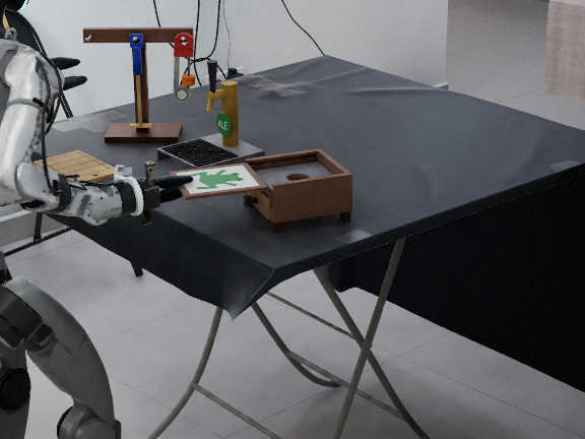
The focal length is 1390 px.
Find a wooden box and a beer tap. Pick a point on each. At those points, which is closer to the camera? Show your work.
Wooden box: at (321, 187), depth ≈ 236.4 cm
Beer tap: at (225, 146), depth ≈ 271.9 cm
Depths: 236.4 < 271.9
Closer to the camera: wooden box
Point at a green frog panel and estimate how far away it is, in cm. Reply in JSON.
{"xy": [202, 184], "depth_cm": 236.5}
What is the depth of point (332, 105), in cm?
302.7
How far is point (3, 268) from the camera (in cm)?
241.5
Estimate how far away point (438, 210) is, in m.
2.44
